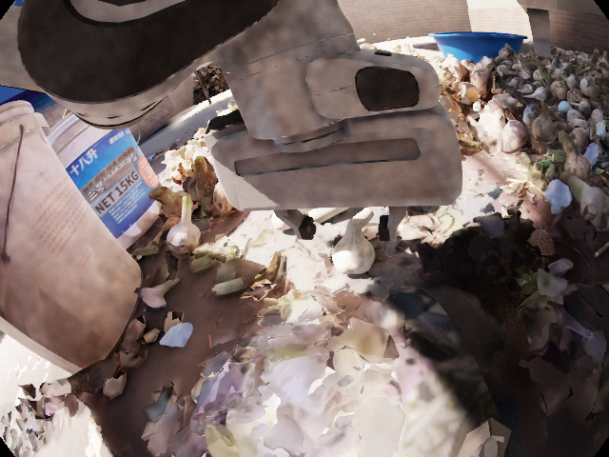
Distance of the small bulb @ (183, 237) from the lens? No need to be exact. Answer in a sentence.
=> It's 36 centimetres away.
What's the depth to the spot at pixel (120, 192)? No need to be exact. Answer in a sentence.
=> It's about 43 centimetres away.
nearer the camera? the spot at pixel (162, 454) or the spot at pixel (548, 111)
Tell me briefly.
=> The spot at pixel (162, 454), by the look of it.
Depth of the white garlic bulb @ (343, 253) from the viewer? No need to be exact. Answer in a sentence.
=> Its depth is about 23 centimetres.
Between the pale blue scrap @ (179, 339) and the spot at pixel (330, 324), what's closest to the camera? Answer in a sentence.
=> The spot at pixel (330, 324) is in front.
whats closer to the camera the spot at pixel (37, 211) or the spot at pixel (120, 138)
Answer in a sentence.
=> The nearer one is the spot at pixel (37, 211).
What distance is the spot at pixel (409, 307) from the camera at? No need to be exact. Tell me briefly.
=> Close to 19 centimetres.
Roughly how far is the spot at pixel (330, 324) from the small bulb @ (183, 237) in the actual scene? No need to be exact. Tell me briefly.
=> Around 27 centimetres.
